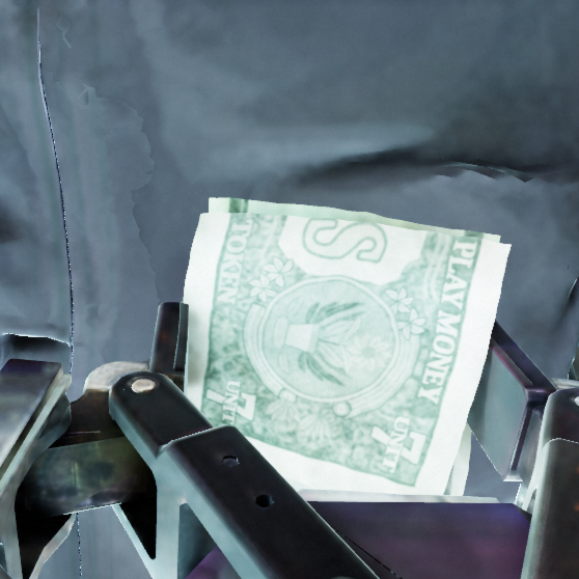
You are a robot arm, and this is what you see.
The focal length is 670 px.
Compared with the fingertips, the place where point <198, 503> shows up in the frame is lower.
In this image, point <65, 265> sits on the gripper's left.
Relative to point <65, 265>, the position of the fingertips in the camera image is lower.
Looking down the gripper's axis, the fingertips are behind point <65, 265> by 0.047 m.
